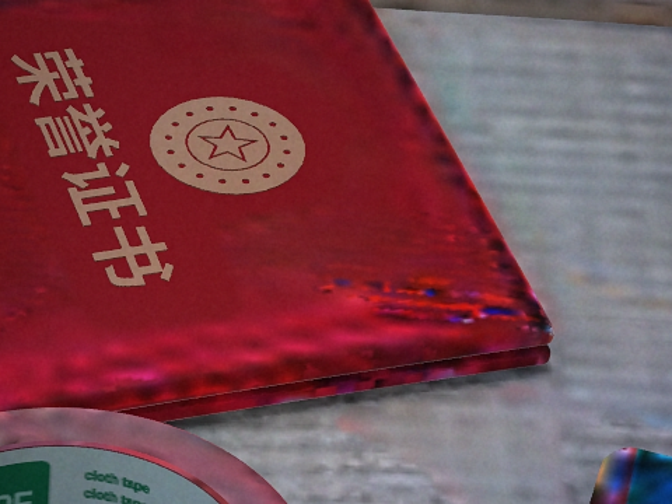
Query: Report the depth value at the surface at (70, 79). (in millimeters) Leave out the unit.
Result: 866
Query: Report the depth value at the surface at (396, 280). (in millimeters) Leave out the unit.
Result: 819
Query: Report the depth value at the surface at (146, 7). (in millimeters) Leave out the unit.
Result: 894
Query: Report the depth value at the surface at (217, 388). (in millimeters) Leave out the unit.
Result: 791
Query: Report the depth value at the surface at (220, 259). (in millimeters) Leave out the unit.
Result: 817
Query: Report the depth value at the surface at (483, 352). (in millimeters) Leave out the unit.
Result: 811
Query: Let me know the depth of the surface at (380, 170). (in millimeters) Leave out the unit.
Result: 850
